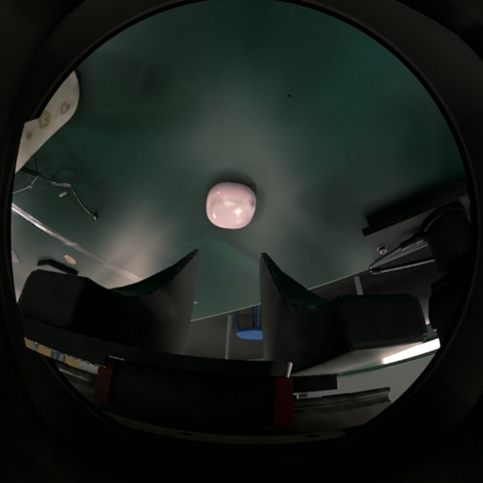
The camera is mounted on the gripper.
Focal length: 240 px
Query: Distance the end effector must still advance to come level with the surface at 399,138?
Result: 9.3 centimetres
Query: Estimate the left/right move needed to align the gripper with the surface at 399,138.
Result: 14.5 centimetres to the right
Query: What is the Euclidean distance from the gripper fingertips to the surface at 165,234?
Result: 17.0 centimetres
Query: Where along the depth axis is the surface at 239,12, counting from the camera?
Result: 9.9 centimetres
